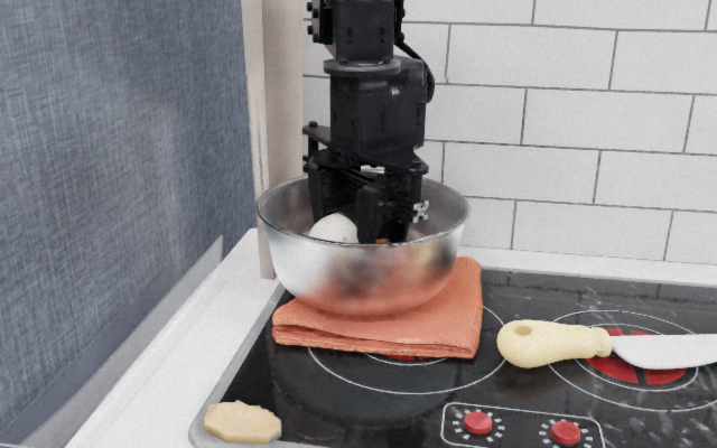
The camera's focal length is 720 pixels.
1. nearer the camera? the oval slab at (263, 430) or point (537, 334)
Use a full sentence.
Between the oval slab at (263, 430) and point (537, 334), the one more in the foreground is the oval slab at (263, 430).
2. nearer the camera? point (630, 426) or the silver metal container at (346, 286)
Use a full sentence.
Between point (630, 426) and the silver metal container at (346, 286), the one more in the foreground is point (630, 426).
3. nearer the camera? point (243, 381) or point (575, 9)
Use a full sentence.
Between point (243, 381) and point (575, 9), the one more in the foreground is point (243, 381).
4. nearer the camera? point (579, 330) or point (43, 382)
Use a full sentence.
Between point (579, 330) and point (43, 382), the one more in the foreground is point (579, 330).
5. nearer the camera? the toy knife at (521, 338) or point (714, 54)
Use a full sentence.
Between the toy knife at (521, 338) and point (714, 54), the one more in the foreground is the toy knife at (521, 338).
